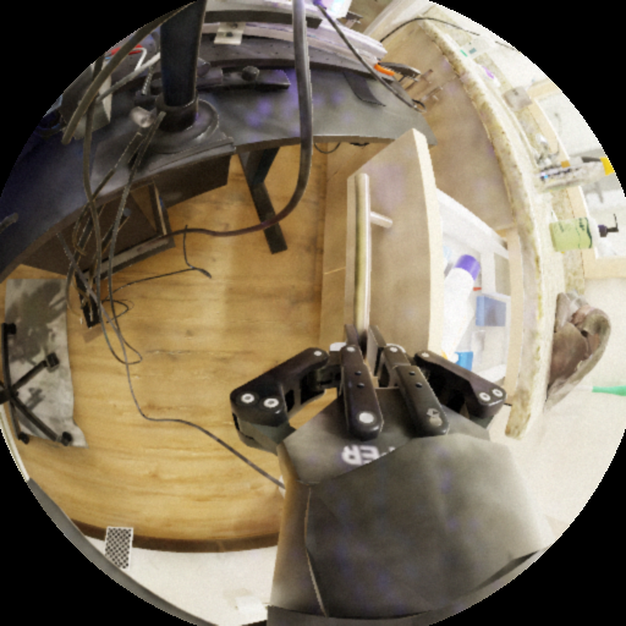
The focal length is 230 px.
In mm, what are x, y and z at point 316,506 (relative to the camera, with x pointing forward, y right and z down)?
(37, 1, 42)

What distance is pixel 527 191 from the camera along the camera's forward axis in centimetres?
19.8

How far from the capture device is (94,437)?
0.56 meters

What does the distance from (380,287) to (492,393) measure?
12.7 centimetres

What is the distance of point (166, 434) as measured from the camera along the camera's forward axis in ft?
2.33

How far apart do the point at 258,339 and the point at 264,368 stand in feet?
0.40

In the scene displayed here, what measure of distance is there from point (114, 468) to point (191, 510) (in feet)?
1.38

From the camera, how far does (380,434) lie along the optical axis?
0.228 ft

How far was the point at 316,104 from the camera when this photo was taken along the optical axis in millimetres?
186

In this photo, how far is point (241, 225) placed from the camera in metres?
0.84

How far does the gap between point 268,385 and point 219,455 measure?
990mm

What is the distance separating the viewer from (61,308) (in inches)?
20.46

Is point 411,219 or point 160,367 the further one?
point 160,367

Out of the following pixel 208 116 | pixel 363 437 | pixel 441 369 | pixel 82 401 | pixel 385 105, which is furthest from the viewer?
pixel 82 401

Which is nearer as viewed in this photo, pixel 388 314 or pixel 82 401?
pixel 388 314

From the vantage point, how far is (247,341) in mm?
857

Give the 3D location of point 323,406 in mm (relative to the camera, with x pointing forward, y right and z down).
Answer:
(992, 47, 427)

